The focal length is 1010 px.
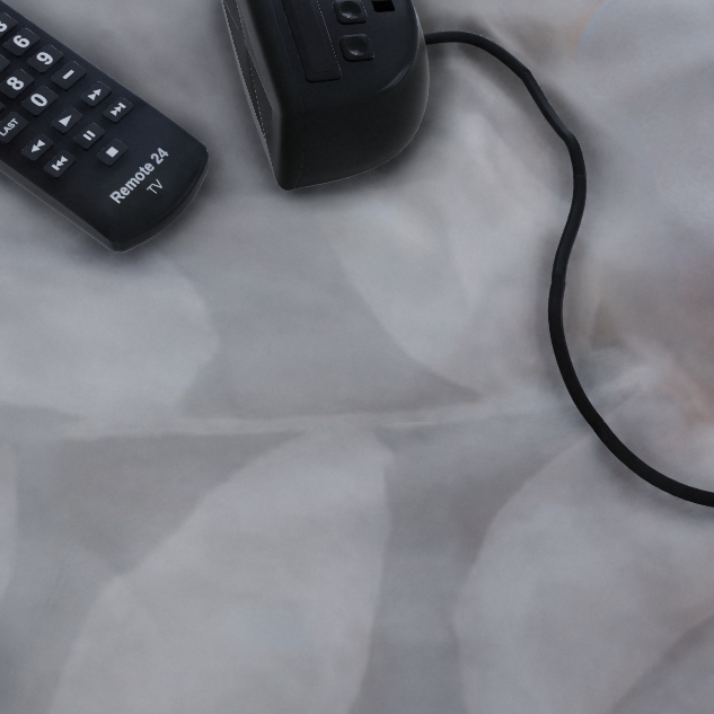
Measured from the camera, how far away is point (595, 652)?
30.4 cm

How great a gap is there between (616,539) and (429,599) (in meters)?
0.064

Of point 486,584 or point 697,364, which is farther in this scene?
point 697,364

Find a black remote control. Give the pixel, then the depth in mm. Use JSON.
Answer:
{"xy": [45, 132], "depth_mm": 355}

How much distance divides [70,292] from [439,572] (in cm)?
15.2

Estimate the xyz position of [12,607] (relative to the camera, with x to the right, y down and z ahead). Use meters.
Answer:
(-0.103, 0.075, 0.306)

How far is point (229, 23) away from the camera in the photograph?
0.386m

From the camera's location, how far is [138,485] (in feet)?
1.062

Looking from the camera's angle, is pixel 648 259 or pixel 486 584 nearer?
pixel 486 584

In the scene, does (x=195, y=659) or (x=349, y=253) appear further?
(x=349, y=253)

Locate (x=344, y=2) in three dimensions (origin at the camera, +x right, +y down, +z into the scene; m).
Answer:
(-0.004, -0.123, 0.358)

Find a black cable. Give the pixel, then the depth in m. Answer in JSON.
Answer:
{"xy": [684, 494], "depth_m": 0.309}

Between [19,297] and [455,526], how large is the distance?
16.2 cm

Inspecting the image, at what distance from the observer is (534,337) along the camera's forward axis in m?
0.342

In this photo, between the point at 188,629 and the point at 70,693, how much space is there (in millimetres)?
37

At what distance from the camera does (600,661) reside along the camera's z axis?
11.93 inches

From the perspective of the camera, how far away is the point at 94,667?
0.972 feet

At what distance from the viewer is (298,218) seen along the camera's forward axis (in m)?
0.365

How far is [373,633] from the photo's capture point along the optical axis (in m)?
0.303

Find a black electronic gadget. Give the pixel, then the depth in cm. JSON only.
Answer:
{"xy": [342, 67], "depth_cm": 34.8}
